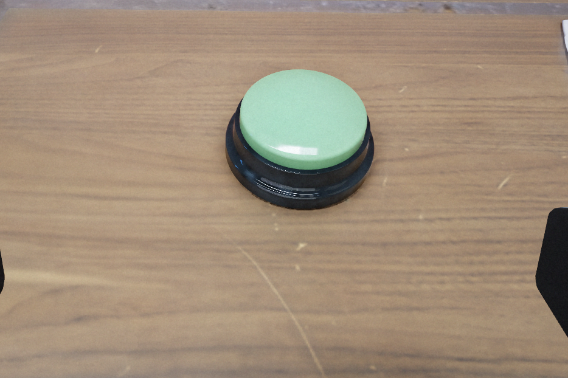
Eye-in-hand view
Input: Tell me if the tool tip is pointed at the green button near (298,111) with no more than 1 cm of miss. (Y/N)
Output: N
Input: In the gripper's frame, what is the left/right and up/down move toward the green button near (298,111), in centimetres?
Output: right 2.6, down 1.1
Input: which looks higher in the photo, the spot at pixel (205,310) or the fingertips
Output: the fingertips
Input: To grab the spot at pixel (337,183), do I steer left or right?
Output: right
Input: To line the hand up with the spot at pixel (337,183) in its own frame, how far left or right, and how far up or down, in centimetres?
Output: right 4.7, down 5.0
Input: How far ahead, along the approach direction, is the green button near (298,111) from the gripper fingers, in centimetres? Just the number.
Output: 16.3
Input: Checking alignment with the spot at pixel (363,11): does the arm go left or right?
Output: right
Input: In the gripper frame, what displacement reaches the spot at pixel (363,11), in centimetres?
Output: right 9.7, up 4.1, forward 31.9
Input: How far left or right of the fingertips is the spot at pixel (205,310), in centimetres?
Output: left 2.2
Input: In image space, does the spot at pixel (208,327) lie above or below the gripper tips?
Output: below
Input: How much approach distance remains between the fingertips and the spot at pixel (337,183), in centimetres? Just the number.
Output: 15.7
